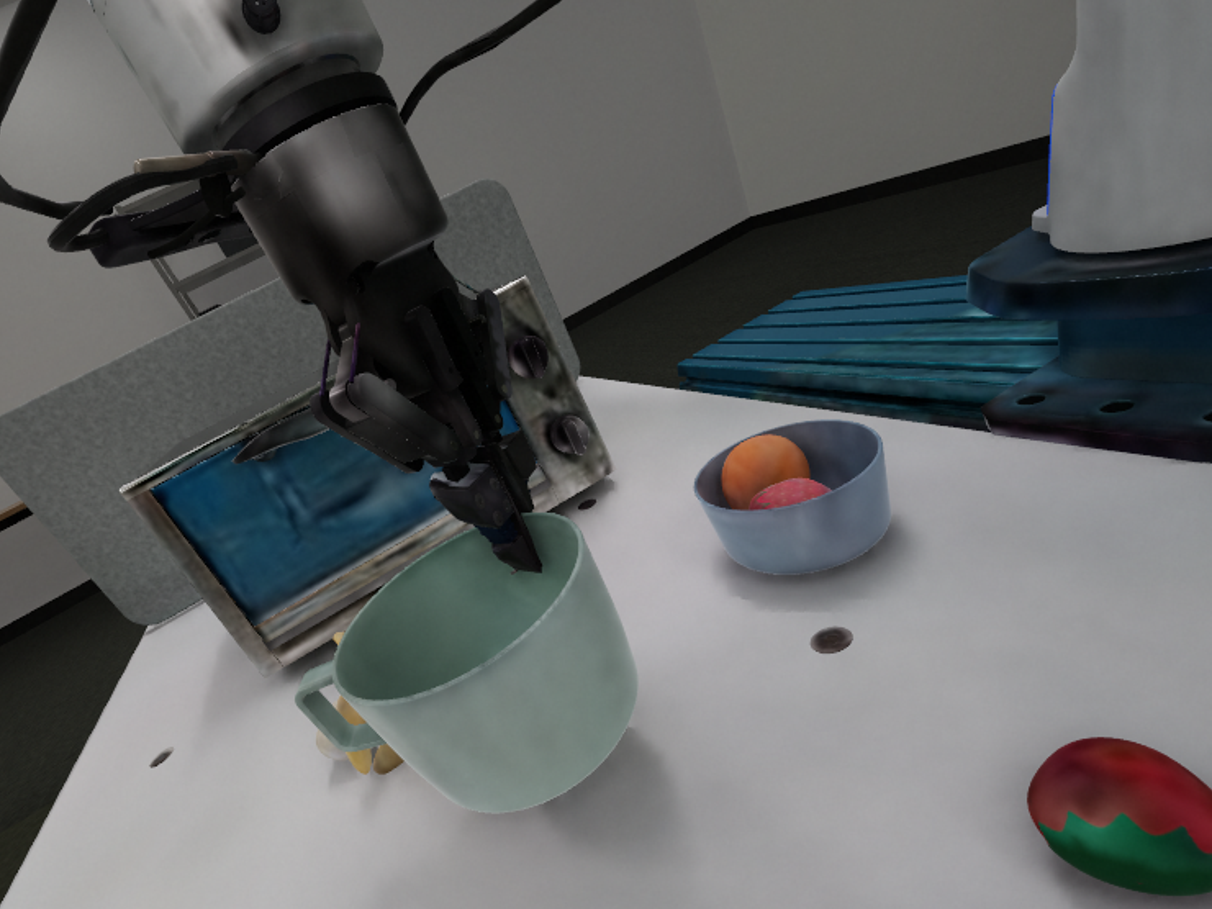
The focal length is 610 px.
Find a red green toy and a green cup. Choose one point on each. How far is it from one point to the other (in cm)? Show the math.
Red green toy: at (1160, 811), depth ≈ 17.2 cm
Green cup: at (531, 696), depth ≈ 23.2 cm
Gap in the image plane ≈ 17.7 cm
Depth gap = 23.2 - 17.2 = 6.0 cm
Distance = √(gap in the image plane² + depth gap²) = √(17.7² + 6.0²) = 18.7 cm
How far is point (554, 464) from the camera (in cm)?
57.5
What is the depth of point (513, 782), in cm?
24.8
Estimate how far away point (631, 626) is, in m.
0.406
